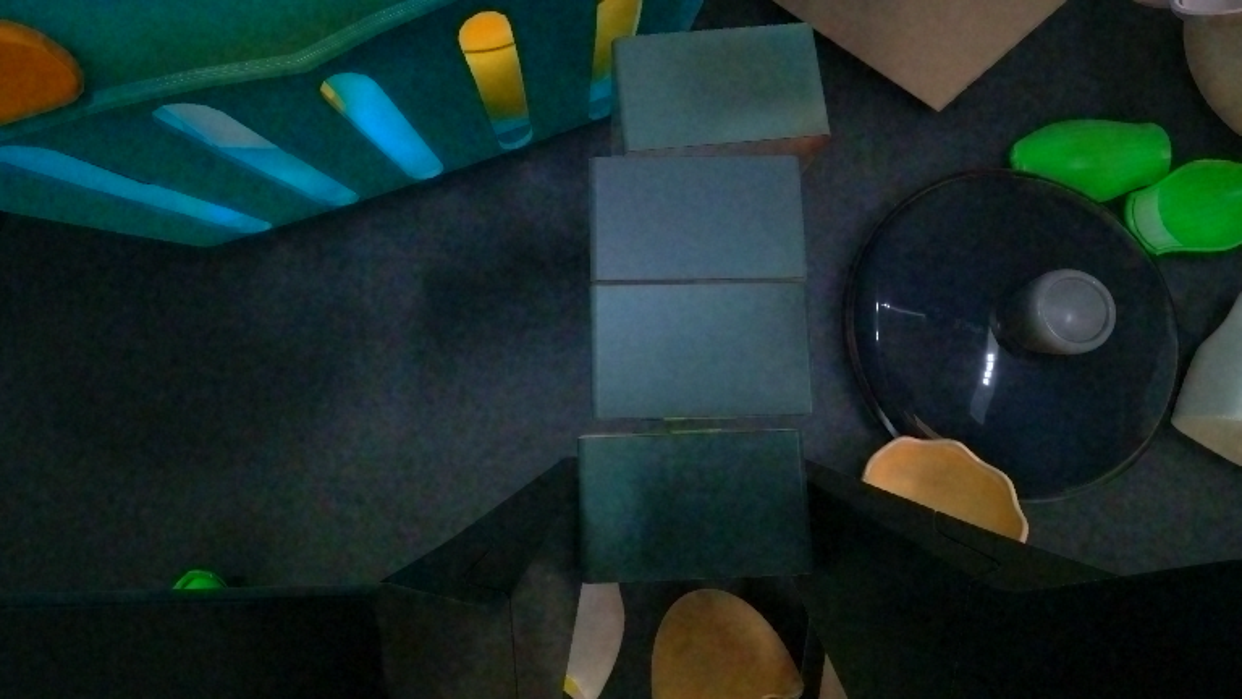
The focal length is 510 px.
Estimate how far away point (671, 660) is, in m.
0.139
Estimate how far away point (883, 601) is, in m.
0.064
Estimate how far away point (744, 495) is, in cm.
7.8
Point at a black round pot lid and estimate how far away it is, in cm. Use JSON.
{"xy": [1076, 379], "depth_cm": 16.5}
